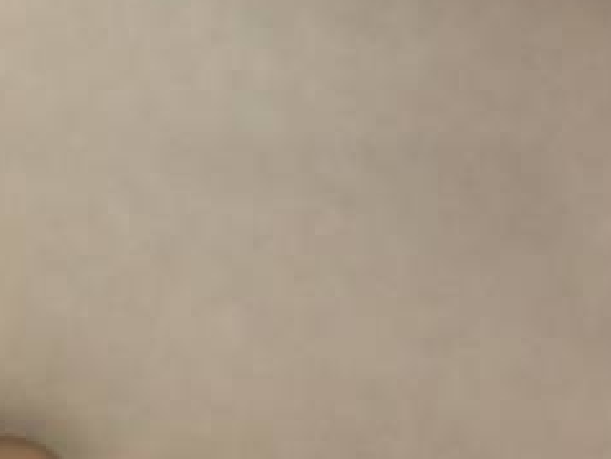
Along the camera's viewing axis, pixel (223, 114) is 0.280 m out.
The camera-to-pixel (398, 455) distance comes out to 0.290 m.
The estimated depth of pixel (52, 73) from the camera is 0.277 m.
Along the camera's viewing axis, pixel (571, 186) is 0.286 m out.
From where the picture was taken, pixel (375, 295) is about 0.286 m away.
